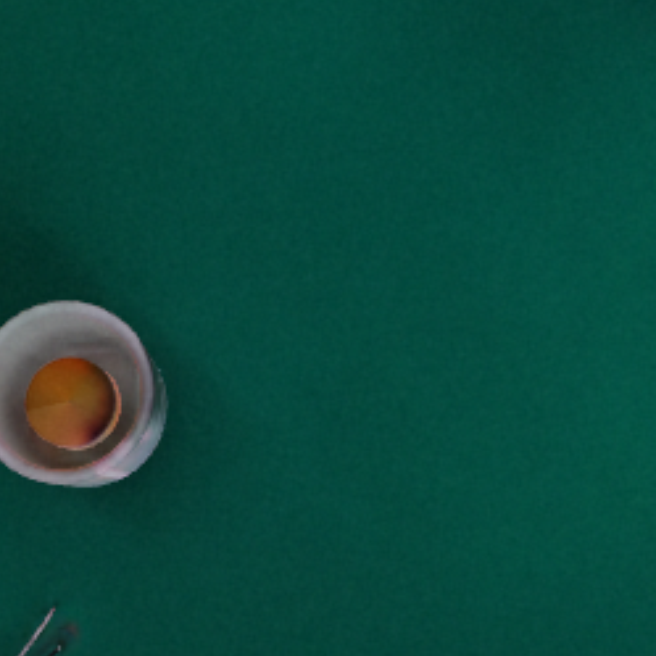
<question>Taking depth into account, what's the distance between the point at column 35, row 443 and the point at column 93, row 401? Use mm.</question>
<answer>About 35 mm.</answer>
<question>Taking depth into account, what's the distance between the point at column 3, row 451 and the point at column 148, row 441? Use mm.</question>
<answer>About 55 mm.</answer>
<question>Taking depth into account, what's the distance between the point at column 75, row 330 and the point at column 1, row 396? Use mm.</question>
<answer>About 38 mm.</answer>
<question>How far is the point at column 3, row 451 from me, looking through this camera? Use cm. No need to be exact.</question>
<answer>About 55 cm.</answer>
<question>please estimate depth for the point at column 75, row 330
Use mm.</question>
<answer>About 595 mm.</answer>
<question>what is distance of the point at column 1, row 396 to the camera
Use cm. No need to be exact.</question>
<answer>About 58 cm.</answer>
